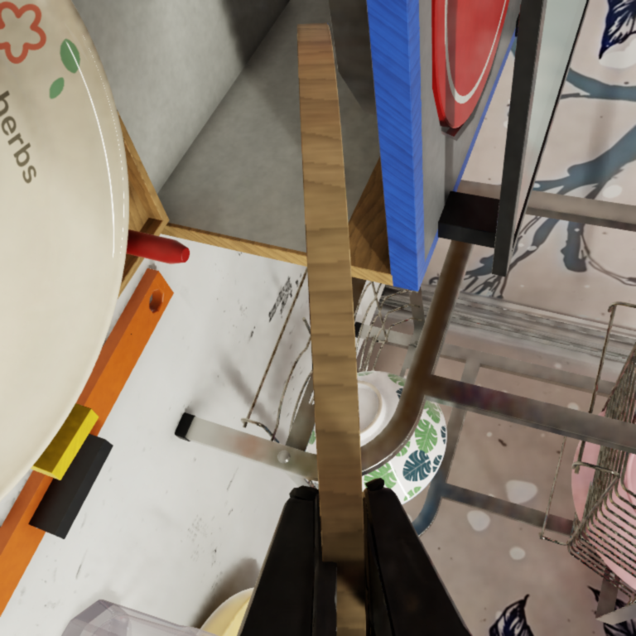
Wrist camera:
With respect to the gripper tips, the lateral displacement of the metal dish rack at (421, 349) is 7.2 centimetres to the right.
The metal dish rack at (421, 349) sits 44.6 centimetres from the camera.
